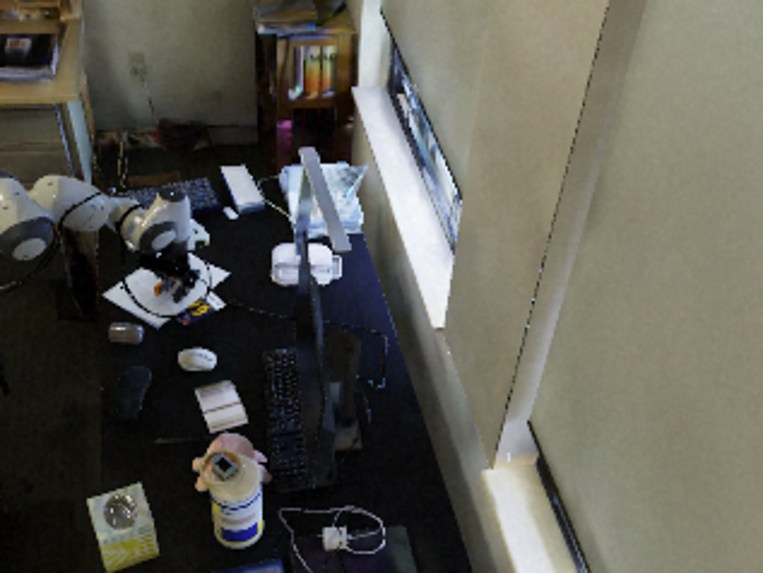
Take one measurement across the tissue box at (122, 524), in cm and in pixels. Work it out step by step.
True size ≈ 16.2 cm
Edge pixels: (112, 491), (134, 562)
Size in the image = √((134 - 112)² + (562 - 491)²) = 74 px
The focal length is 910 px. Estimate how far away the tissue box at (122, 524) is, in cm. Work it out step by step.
Distance from the camera = focal length × true size / size in the image = 910 × 16.2 / 74 = 199.2 cm
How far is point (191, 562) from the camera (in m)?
2.005
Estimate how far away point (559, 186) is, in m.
1.648
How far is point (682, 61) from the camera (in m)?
1.307
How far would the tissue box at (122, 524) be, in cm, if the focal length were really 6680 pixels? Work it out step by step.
Distance from the camera = focal length × true size / size in the image = 6680 × 16.2 / 74 = 1462.4 cm
